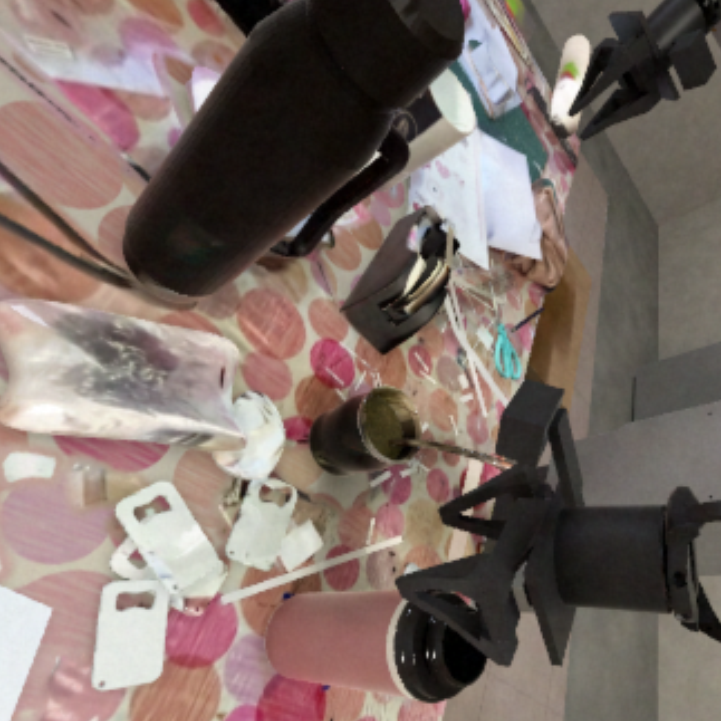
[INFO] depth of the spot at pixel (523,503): 28.3 cm
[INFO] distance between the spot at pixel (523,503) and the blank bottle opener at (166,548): 28.9 cm
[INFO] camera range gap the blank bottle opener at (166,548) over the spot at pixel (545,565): 18.3 cm
